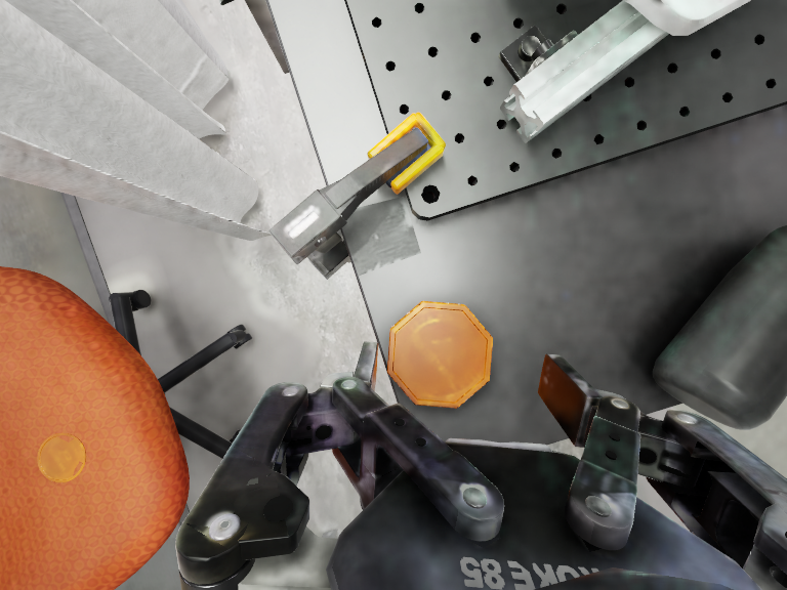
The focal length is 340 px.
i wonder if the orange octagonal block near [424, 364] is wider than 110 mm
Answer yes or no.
no

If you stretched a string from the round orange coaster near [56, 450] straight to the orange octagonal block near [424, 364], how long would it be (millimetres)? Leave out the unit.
570

